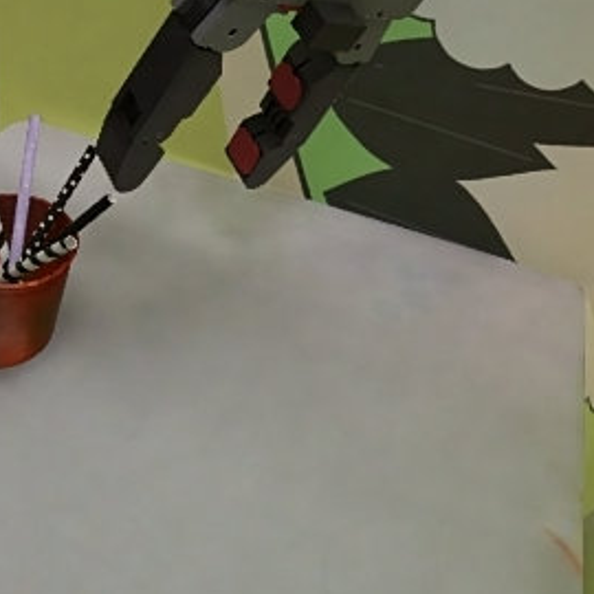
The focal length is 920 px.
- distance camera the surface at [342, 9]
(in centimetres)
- 60 cm or so.
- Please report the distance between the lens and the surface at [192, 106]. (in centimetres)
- Close to 62 cm.
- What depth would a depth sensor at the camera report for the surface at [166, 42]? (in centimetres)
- Around 59 cm.
